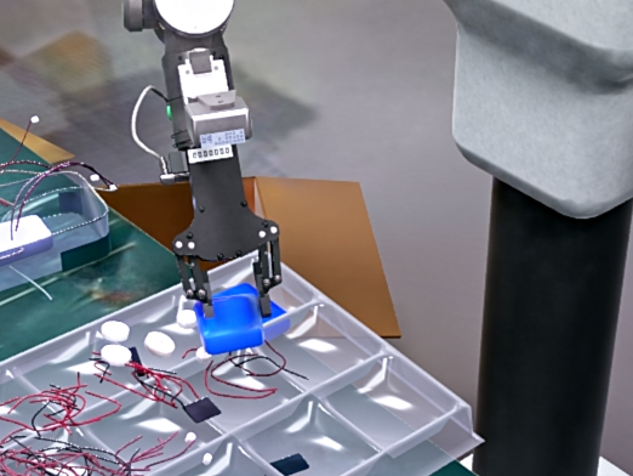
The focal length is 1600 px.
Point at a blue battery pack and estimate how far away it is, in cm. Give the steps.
Pixel: (240, 327)
Opposite edges: (197, 330), (261, 317)
Span in the image = sqrt((261 - 197)^2 + (330 - 317)^2) = 65 px
Actual span: about 5.4 cm
Depth = focal length * actual span / span in the image = 1600 * 5.4 / 65 = 132.9 cm
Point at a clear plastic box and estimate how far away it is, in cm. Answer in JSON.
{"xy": [75, 217], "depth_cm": 162.0}
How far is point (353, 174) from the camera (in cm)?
307.3
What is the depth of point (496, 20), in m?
1.313
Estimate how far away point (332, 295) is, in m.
2.114
